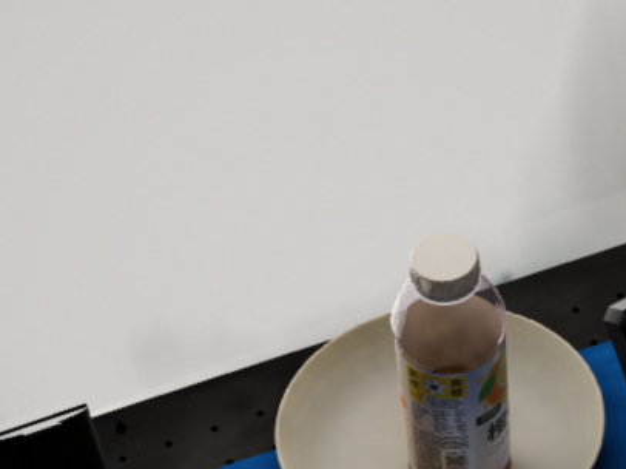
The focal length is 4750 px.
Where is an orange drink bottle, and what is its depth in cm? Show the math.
Pixel: (440, 392)
Opposite edges: (401, 393), (508, 388)
Size in pixels = √((508 − 401)² + (393 − 388)²) = 107 px
Real size ≈ 6.4 cm
Depth = focal length × real size / size in pixels = 4750 × 6.4 / 107 = 284.1 cm
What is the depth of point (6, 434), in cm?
230.5
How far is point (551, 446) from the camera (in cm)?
289.5
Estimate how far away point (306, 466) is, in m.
2.892
